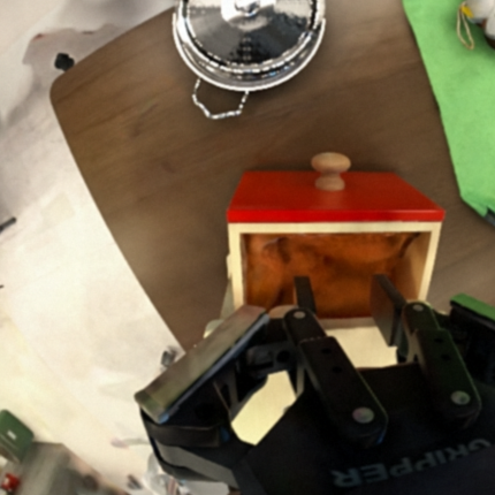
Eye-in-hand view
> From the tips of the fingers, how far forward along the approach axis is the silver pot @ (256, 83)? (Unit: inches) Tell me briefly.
The silver pot @ (256, 83): 2.6 inches.
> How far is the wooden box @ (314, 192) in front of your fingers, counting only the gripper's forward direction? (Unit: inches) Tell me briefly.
1.4 inches.
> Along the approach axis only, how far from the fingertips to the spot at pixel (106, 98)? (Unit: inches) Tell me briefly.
Approximately 3.7 inches.
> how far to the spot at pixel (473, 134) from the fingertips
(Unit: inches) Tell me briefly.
Close to 7.3 inches.
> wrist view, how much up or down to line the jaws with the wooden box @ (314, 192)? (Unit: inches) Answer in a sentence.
That's 1.8 inches up, gripper frame.
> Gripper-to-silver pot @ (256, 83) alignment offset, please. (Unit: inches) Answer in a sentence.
Move the gripper 1.8 inches to the left and 4.5 inches up.
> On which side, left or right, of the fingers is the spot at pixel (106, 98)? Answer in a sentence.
Pretty sure it's left.
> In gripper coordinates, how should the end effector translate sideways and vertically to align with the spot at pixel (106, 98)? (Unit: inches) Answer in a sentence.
The in-plane displacement from the gripper axis to the spot at pixel (106, 98) amounts to 6.6 inches to the left and 4.5 inches up.
